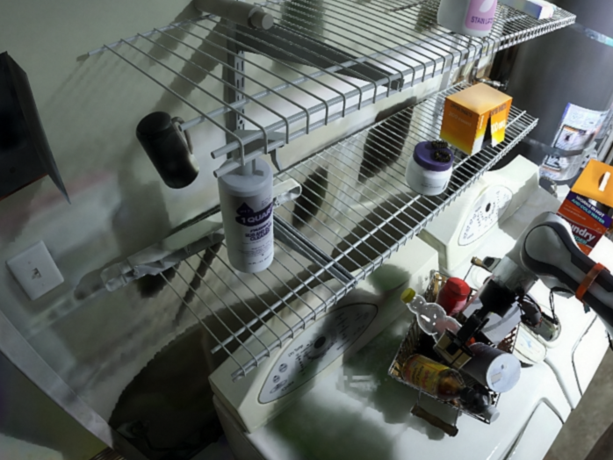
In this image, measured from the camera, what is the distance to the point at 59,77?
457 mm

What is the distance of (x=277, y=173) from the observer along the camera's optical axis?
3.097ft

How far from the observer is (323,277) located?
151.7 centimetres

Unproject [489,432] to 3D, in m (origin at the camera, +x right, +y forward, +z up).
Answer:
(0.423, 0.823, -0.467)

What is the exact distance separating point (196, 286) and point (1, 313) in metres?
0.475

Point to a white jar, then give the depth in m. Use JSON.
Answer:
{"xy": [431, 182], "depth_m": 0.851}

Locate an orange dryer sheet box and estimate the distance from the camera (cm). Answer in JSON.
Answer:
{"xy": [485, 104], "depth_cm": 94.3}

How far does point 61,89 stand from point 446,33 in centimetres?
56.5

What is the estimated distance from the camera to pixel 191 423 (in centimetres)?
142.1

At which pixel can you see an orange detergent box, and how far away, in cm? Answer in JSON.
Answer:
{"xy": [599, 194], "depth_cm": 98.6}

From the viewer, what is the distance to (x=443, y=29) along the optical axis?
3.654ft

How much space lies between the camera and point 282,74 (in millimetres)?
767

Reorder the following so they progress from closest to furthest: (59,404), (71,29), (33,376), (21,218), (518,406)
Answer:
(71,29) → (21,218) → (33,376) → (59,404) → (518,406)

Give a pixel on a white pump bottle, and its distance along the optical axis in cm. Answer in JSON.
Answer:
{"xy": [239, 206], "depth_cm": 58.7}

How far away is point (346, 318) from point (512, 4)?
32.50 inches

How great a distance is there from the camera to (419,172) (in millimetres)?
853

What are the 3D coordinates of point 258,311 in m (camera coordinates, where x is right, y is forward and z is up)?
(-0.150, 1.284, -0.254)

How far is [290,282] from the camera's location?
1.329 m

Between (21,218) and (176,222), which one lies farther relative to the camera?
(176,222)

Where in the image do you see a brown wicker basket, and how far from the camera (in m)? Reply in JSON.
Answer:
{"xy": [449, 430], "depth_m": 0.706}

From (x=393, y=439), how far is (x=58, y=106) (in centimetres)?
87.7

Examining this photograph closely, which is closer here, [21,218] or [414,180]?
[21,218]
